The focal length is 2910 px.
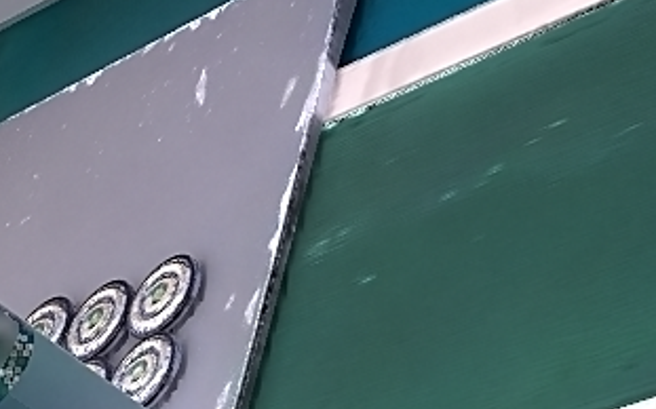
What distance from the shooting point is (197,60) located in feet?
5.011

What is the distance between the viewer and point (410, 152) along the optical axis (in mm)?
1341

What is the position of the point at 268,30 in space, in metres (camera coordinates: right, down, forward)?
(-0.030, -0.089, 1.488)

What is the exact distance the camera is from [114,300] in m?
1.430

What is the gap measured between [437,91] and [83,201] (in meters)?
0.258

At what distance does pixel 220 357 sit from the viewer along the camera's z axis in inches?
52.84

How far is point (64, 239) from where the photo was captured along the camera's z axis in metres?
1.525

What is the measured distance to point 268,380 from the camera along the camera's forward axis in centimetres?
131.5

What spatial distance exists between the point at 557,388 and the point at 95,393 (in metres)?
0.184

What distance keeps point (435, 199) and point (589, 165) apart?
0.321 ft

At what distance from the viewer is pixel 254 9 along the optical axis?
1.512m

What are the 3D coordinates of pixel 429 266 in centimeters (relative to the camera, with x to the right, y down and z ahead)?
(4.4, 2.7, 127.3)

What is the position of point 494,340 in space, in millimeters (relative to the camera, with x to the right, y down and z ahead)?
(69, 56, 1204)

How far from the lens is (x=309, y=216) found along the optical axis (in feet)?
4.509

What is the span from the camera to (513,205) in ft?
4.107
